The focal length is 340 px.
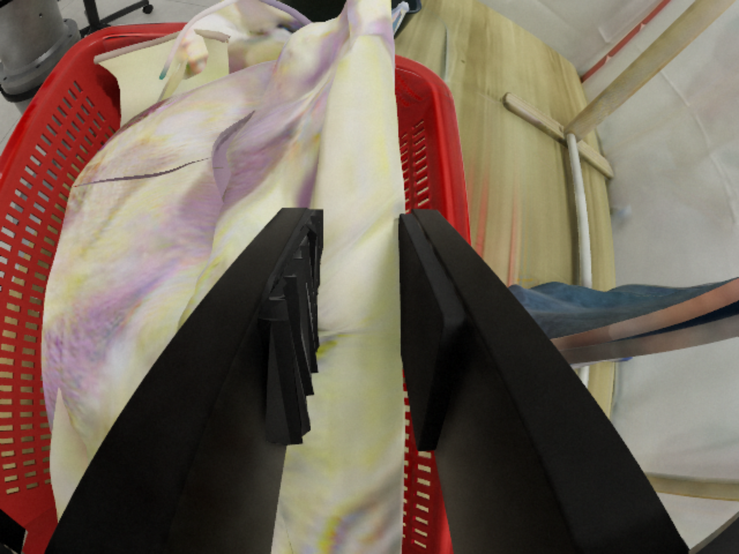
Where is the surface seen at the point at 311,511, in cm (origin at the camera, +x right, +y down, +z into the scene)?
(-1.3, 5.3, 6.3)

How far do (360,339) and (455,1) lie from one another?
65.7 cm

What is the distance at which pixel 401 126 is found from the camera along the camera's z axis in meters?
0.215

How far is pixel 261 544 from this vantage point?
30 millimetres

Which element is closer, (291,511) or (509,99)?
(291,511)

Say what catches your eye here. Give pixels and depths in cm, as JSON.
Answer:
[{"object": "wooden drying rack", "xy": [577, 127], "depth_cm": 37.1}]

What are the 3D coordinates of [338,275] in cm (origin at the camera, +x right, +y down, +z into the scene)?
(-0.7, 0.0, 7.5)

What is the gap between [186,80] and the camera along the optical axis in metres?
0.157

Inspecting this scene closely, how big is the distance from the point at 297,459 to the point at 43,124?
0.718ft

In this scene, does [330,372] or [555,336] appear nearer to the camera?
[330,372]

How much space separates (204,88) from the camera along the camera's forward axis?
142 mm

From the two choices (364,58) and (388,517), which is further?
(364,58)

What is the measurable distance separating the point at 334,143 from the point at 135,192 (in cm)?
9.3

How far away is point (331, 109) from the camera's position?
0.087 metres

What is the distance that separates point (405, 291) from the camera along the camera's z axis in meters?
0.067

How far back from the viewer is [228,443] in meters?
0.026

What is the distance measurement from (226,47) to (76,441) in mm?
215

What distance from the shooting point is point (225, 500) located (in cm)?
2.3
